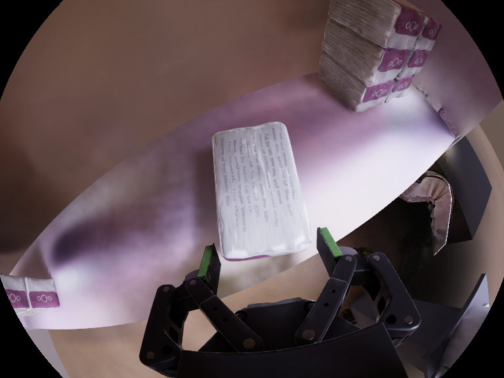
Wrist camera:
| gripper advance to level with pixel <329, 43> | 109 mm |
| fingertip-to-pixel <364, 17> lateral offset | 108 mm right |
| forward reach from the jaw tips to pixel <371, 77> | 63 mm |
